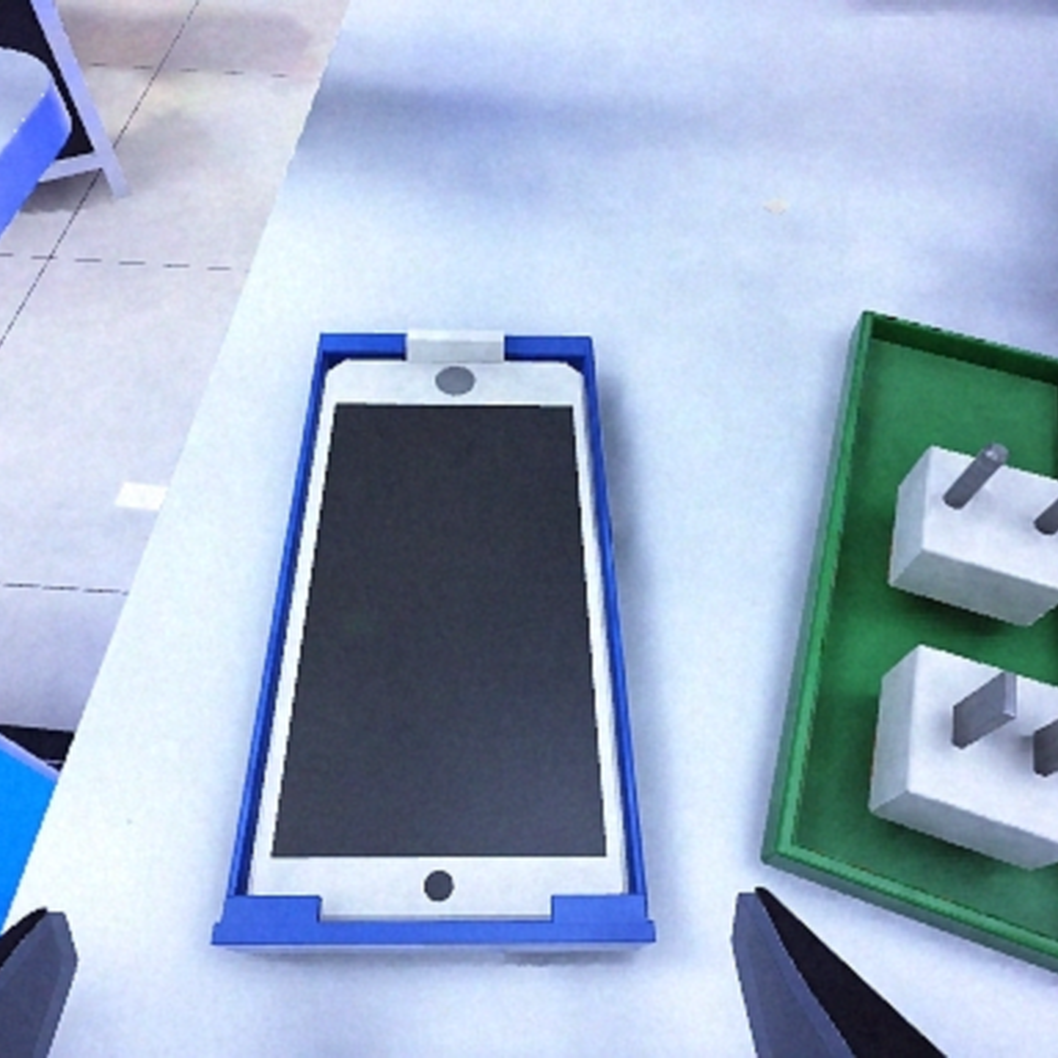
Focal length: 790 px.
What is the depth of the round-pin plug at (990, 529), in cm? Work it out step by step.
Real size ~ 2.8 cm
Edges: (967, 608), (1009, 468)
Apparent size = sqrt((1009 - 967)**2 + (608 - 468)**2) = 146 px
Depth = focal length * real size / apparent size = 790 * 2.8 / 146 = 15.2 cm
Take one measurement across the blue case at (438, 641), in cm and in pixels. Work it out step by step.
Real size ~ 6.4 cm
Edges: (267, 641), (622, 641)
Apparent size = 622 - 267 = 355 px
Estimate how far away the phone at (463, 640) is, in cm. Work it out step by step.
Real size ~ 5.7 cm
Edges: (287, 640), (606, 640)
Apparent size = 606 - 287 = 319 px
Depth = focal length * real size / apparent size = 790 * 5.7 / 319 = 14.1 cm
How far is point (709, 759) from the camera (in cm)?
14.3
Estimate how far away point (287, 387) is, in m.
0.189
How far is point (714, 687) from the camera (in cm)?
15.0
